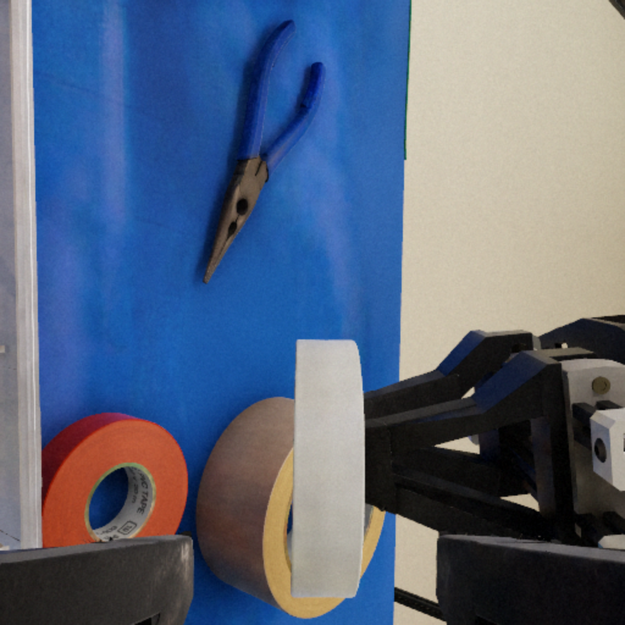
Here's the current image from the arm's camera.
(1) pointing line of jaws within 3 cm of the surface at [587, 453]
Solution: no
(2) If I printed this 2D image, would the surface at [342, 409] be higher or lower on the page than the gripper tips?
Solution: higher
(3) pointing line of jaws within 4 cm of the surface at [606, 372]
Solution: no
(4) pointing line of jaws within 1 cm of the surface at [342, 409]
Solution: no
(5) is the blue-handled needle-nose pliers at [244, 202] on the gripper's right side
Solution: no
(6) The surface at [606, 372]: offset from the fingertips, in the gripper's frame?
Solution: 7.6 cm to the right, then 3.2 cm up, then 3.6 cm forward
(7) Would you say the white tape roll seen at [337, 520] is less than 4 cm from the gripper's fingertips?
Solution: yes
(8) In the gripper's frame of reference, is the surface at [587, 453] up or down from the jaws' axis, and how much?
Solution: 1.0 cm up
